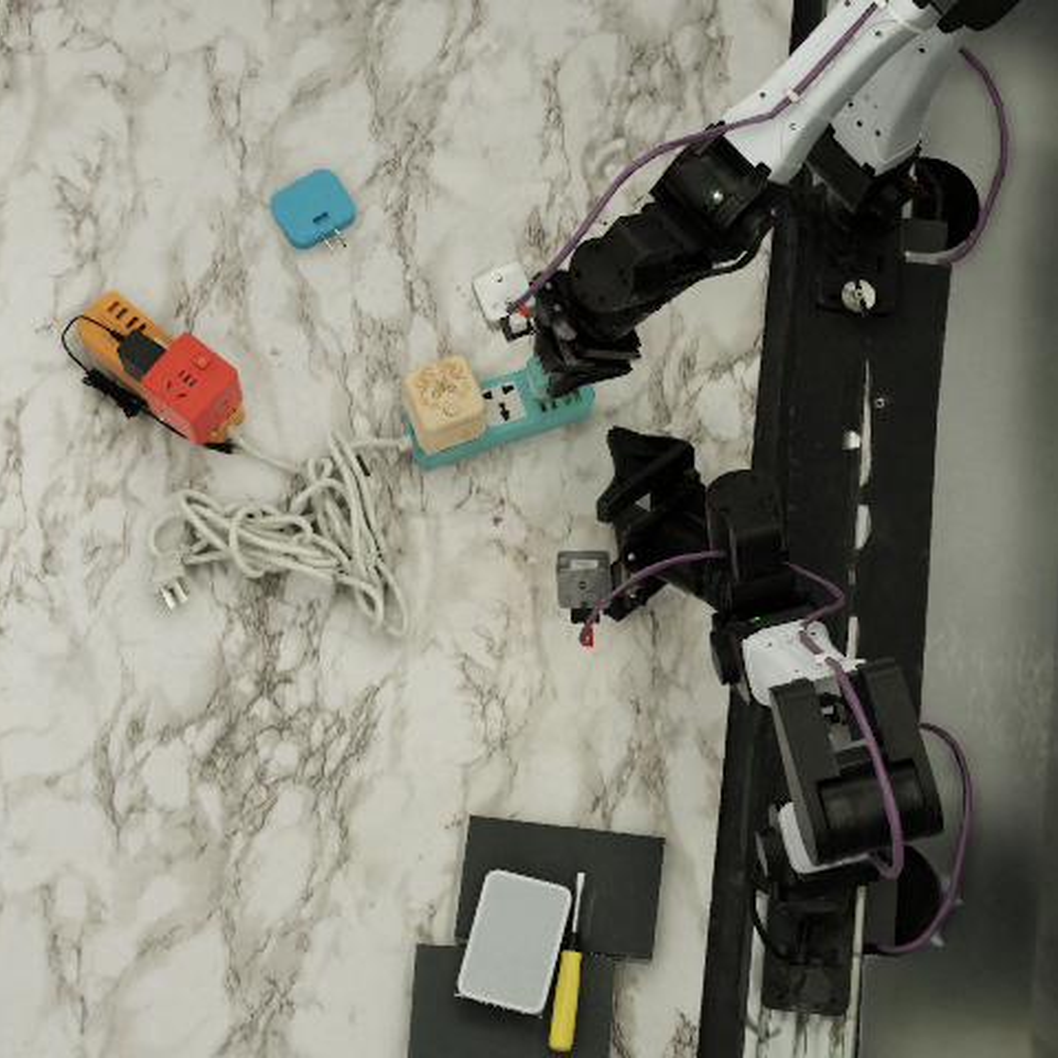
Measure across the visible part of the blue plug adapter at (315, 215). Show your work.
True span ≈ 6.6 cm
Opposite edges: (284, 233), (350, 197)
Span in the image = √((350 − 284)² + (233 − 197)²) = 75 px
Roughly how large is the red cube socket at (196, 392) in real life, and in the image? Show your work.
True span ≈ 7.6 cm
Opposite edges: (160, 359), (225, 418)
Span in the image = √((225 − 160)² + (418 − 359)²) = 88 px
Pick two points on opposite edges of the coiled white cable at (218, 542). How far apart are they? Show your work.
True span ≈ 14.4 cm
Opposite edges: (150, 552), (312, 529)
Span in the image = √((312 − 150)² + (552 − 529)²) = 164 px
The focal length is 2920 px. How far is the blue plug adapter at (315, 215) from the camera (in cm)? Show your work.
Depth = focal length × true span / span in the image = 2920 × 6.6 / 75 = 257.0 cm
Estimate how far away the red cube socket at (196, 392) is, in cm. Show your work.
Depth = focal length × true span / span in the image = 2920 × 7.6 / 88 = 252.2 cm
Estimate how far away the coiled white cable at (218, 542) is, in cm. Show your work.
Depth = focal length × true span / span in the image = 2920 × 14.4 / 164 = 256.4 cm
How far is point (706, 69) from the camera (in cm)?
259.8
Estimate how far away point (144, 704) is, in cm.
241.9
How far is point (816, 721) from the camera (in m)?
1.988
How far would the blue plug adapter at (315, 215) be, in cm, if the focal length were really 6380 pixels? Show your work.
Depth = focal length × true span / span in the image = 6380 × 6.6 / 75 = 561.4 cm
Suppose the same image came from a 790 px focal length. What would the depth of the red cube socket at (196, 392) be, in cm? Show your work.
Depth = focal length × true span / span in the image = 790 × 7.6 / 88 = 68.2 cm
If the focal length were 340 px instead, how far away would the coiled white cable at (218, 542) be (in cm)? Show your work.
Depth = focal length × true span / span in the image = 340 × 14.4 / 164 = 29.9 cm
